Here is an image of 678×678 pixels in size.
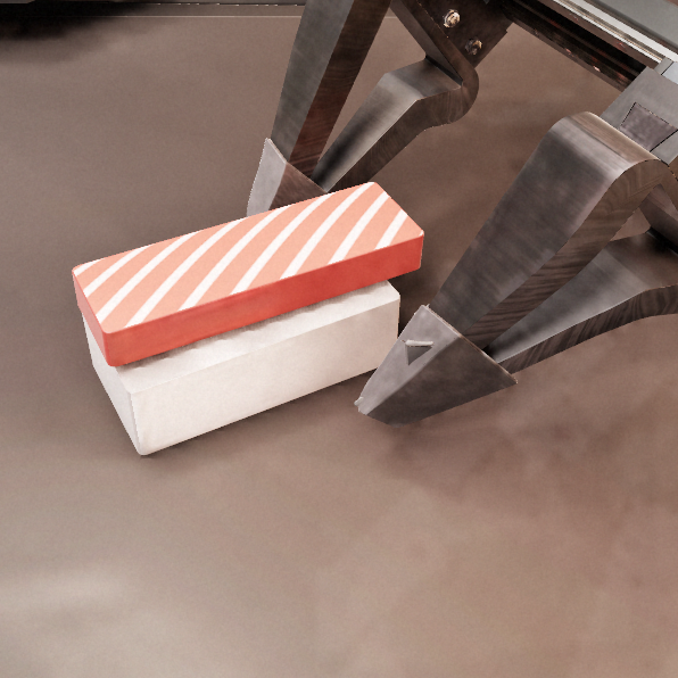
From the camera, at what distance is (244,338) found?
8.84 inches

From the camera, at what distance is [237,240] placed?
230 mm

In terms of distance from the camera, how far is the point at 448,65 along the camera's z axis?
263 millimetres

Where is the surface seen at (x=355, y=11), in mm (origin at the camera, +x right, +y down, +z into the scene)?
(4, -77, 235)

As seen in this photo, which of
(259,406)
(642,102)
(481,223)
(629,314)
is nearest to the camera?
(642,102)

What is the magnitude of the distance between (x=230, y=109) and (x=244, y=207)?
0.189 feet

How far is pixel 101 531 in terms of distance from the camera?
0.211 m

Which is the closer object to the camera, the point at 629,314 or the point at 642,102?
the point at 642,102

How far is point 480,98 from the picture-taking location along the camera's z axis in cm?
34.7

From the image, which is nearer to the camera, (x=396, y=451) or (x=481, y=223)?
(x=396, y=451)

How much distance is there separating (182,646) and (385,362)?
0.071 metres

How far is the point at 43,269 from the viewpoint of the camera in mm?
276

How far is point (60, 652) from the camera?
0.190 meters

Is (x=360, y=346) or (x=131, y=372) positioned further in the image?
(x=360, y=346)

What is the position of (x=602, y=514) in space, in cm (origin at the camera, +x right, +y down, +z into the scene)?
(5.6, 3.8, 21.7)

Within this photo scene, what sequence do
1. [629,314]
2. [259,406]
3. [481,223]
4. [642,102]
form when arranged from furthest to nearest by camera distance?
[481,223]
[259,406]
[629,314]
[642,102]

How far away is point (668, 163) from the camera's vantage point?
0.179 metres

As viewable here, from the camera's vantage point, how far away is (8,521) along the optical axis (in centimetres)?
21.3

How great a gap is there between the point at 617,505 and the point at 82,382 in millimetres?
128

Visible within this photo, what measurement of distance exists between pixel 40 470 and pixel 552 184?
127mm

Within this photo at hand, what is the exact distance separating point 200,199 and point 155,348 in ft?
0.315

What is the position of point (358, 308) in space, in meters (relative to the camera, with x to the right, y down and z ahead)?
(0.005, -0.007, 0.233)

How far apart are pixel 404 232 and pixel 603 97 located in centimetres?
14.9
